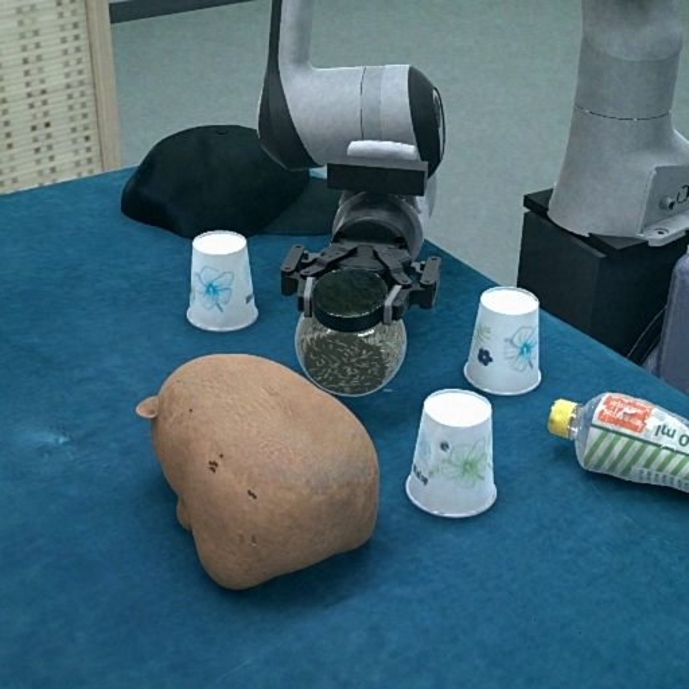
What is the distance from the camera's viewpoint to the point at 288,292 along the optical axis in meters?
1.032

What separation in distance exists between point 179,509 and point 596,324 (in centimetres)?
65.9

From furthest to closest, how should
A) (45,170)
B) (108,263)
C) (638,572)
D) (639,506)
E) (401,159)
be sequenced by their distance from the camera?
1. (45,170)
2. (108,263)
3. (401,159)
4. (639,506)
5. (638,572)

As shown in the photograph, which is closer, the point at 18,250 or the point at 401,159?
the point at 401,159

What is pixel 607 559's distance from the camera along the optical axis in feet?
2.928

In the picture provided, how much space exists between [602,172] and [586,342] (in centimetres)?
25.6

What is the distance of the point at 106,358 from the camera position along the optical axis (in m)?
1.126

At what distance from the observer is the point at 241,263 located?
115.5cm

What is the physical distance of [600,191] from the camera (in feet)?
4.390

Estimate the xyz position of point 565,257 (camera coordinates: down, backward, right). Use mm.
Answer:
(-103, -1389, 262)

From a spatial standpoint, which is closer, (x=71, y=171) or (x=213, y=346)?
(x=213, y=346)

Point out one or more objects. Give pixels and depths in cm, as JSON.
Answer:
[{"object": "brown capybara", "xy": [280, 435], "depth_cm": 82.0}, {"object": "white cup", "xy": [460, 450], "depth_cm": 90.5}, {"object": "plastic bottle", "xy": [630, 438], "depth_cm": 93.9}, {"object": "seed jar", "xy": [358, 362], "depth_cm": 99.9}]

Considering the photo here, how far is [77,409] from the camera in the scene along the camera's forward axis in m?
1.051

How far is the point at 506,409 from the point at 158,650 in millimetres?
407

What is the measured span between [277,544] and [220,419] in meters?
0.100

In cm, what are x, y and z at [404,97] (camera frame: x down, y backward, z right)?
(-23.6, -112.1, 5.7)

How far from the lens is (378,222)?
1068 mm

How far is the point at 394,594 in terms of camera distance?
0.856 m
